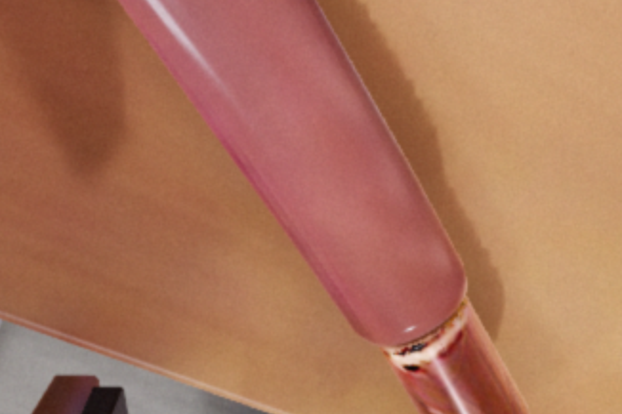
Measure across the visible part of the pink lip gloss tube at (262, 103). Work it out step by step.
Actual span ≈ 2.1 cm
Edge pixels: (216, 137), (343, 46)
Span in pixels = √((343 − 216)² + (137 − 46)²) = 156 px
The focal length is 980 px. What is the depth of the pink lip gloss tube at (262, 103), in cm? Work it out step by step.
Distance from the camera = focal length × actual span ÷ span in pixels = 980 × 2.1 ÷ 156 = 13.2 cm
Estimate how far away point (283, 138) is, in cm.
13.0
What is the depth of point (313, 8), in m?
0.133
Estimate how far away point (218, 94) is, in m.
0.129
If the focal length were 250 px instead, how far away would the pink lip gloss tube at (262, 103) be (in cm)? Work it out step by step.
Distance from the camera = focal length × actual span ÷ span in pixels = 250 × 2.1 ÷ 156 = 3.4 cm
